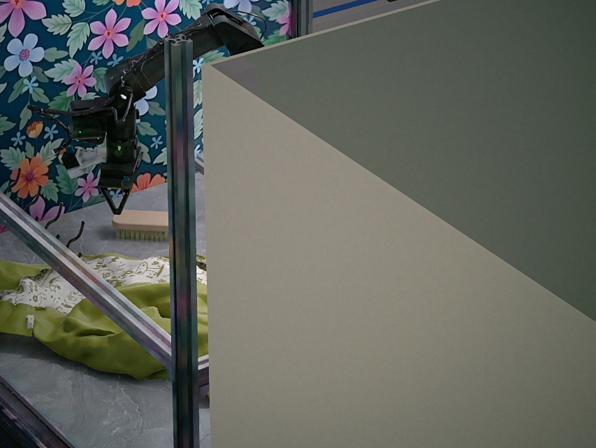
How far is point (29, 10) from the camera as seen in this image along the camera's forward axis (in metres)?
4.620

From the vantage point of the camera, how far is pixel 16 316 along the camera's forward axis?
4349mm

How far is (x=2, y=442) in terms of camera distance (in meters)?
4.241

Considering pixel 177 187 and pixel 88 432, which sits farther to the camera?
pixel 88 432

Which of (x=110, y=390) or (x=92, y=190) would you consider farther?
(x=92, y=190)

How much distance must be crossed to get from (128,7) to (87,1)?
98mm

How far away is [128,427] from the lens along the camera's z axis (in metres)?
4.108

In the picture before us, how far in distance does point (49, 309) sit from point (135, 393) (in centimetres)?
30.5

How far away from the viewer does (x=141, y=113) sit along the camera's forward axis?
488.4 cm

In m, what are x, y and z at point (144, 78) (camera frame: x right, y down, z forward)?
(-0.292, -0.278, 4.520)

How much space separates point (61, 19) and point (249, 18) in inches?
17.59

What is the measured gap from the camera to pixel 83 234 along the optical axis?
4.708 meters

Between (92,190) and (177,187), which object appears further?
(92,190)

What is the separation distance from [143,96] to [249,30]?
0.784 ft

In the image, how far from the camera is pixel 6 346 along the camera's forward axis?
4.342 meters

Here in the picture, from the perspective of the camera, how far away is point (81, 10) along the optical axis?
15.386 feet

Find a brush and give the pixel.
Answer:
(137, 227)

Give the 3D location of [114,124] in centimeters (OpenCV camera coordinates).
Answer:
(-35.2, -19.0, 456.0)
